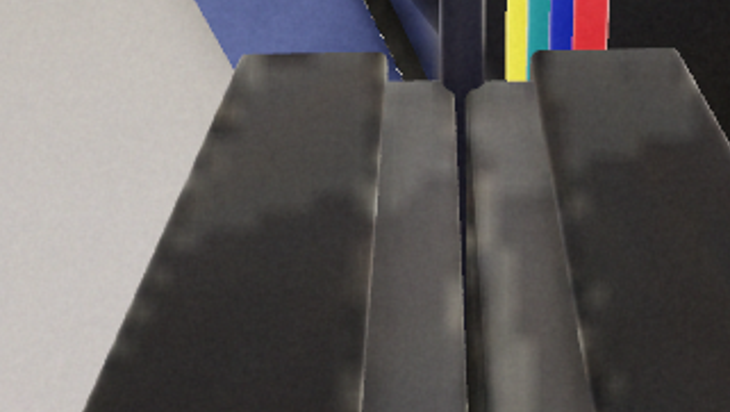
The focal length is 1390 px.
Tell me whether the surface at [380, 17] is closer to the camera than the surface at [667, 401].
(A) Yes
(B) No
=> (B)
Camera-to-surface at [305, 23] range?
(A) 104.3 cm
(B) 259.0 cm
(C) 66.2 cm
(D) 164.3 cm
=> (A)
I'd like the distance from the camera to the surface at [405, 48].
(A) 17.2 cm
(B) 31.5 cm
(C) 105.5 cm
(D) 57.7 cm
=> (C)
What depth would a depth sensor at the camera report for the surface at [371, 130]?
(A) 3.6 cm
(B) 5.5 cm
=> (B)
